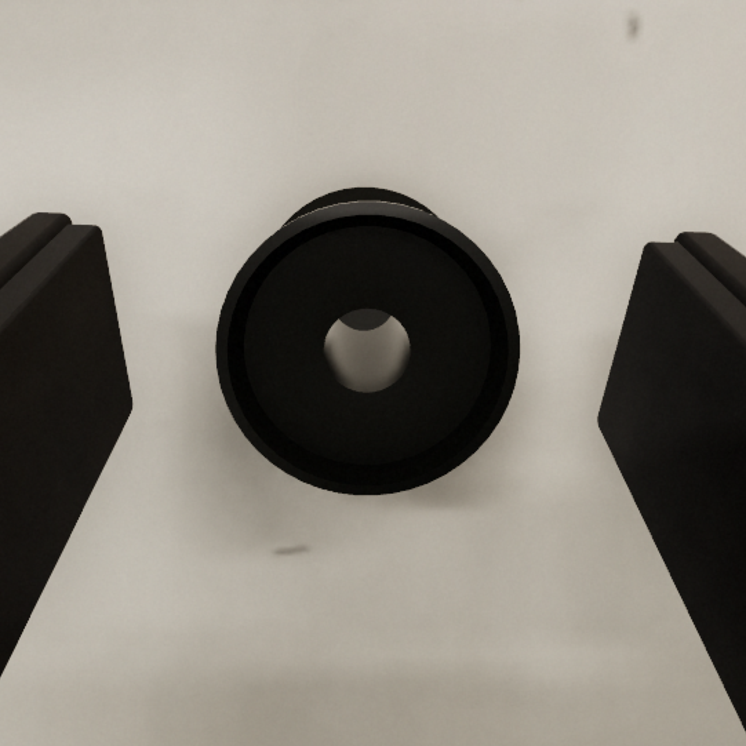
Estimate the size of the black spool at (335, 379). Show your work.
Actual size ~ 3.1 cm
Opposite edges: (262, 454), (473, 242)
Size in pixels = sqrt((473 - 262)**2 + (454 - 242)**2) = 299 px
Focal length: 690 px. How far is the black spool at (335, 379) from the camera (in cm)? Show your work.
Distance from the camera = focal length * actual size / size in pixels = 690 * 3.1 / 299 = 7.2 cm
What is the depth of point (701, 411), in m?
0.06
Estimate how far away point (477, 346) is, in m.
0.07
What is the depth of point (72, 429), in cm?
6.3
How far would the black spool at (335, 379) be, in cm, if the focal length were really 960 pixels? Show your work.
Distance from the camera = focal length * actual size / size in pixels = 960 * 3.1 / 299 = 10.0 cm
